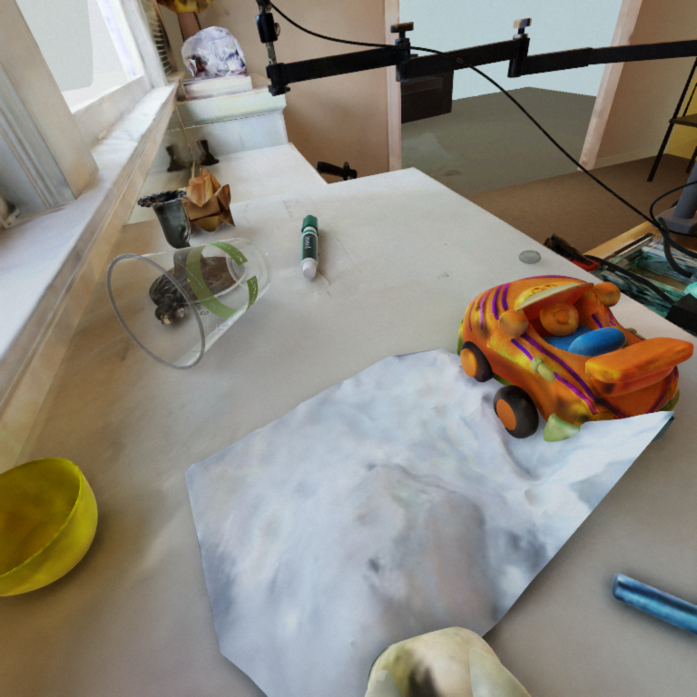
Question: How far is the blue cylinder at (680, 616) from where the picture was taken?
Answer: About 14.3 centimetres.

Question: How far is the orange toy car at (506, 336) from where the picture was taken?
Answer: About 21.2 centimetres.

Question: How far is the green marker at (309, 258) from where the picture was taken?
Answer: About 37.5 centimetres.

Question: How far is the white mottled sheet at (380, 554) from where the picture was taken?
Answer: About 14.7 centimetres.

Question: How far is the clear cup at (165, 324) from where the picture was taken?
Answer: About 31.8 centimetres.

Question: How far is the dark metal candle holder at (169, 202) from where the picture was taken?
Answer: About 32.6 centimetres.

